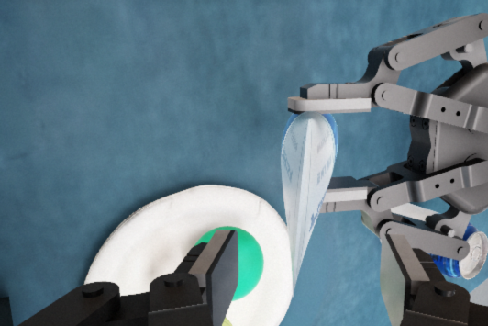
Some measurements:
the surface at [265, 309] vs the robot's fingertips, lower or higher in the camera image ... lower
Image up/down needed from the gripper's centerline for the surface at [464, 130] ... up
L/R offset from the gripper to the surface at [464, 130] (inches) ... 3.2 to the right
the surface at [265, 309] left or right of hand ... left
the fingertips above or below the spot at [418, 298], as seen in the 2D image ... above
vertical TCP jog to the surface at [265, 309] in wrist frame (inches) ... 6.7 down
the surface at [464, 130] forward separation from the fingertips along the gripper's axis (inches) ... 3.5
